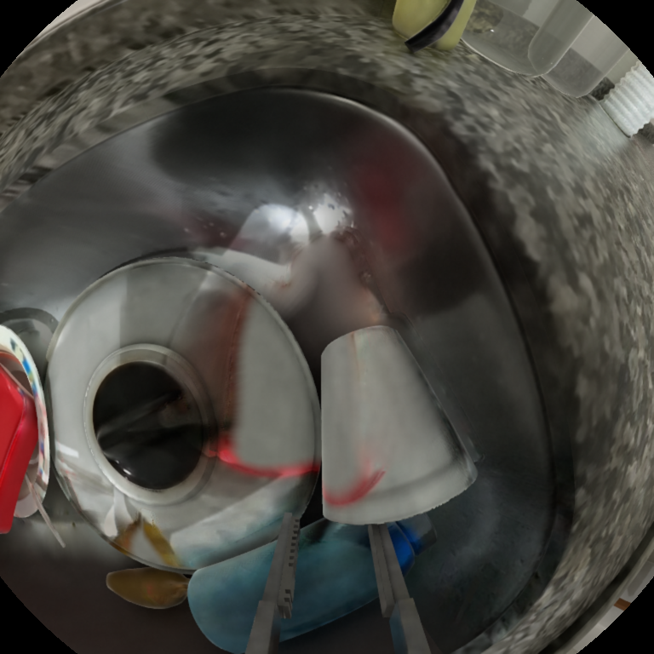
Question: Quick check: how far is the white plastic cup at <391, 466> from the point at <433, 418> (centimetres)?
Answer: 3.2 cm

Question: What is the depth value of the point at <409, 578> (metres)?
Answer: 0.128 m

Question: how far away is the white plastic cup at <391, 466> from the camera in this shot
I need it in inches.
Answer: 4.3 in

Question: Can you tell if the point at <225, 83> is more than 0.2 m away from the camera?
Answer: No

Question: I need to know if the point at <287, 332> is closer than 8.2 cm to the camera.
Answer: No

